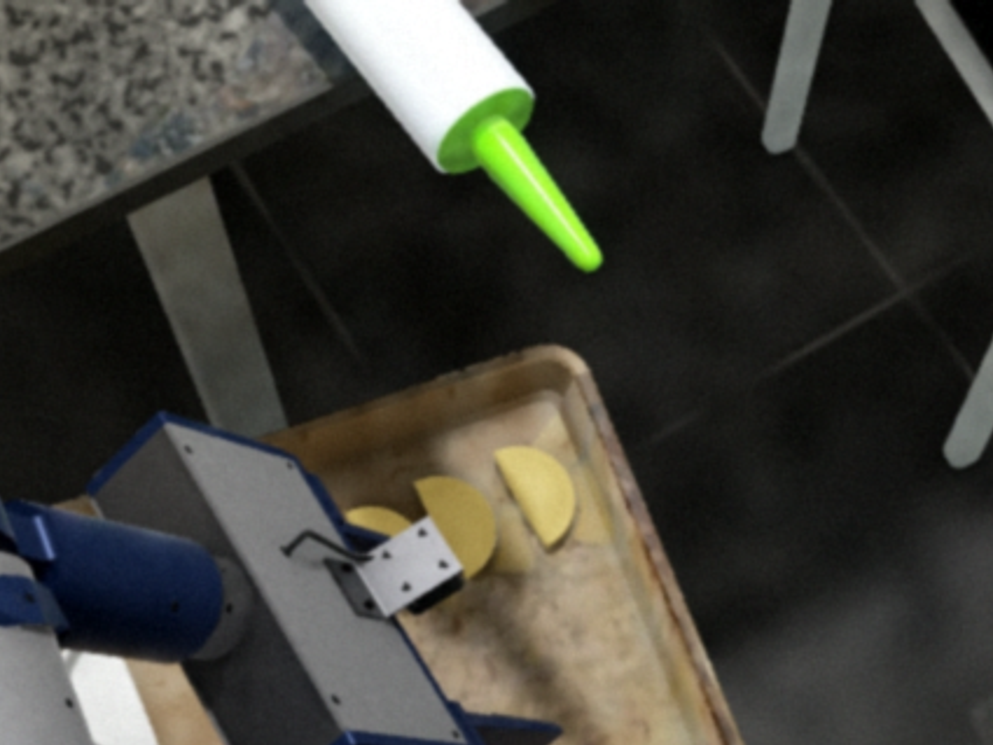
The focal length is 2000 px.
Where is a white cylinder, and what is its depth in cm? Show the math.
Location: (456, 75)
Edge pixels: (425, 154), (520, 78)
Apparent size = sqrt((520 - 425)^2 + (154 - 78)^2) = 122 px
Real size ≈ 4.7 cm
Depth = focal length * real size / apparent size = 2000 * 4.7 / 122 = 77.0 cm
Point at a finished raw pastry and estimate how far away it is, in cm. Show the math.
Location: (536, 468)
Edge pixels: (519, 446), (565, 529)
Apparent size = sqrt((565 - 519)^2 + (529 - 446)^2) = 95 px
Real size ≈ 5.1 cm
Depth = focal length * real size / apparent size = 2000 * 5.1 / 95 = 107.4 cm
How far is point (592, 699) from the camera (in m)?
0.995
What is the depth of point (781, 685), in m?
1.439
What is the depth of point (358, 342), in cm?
154.6
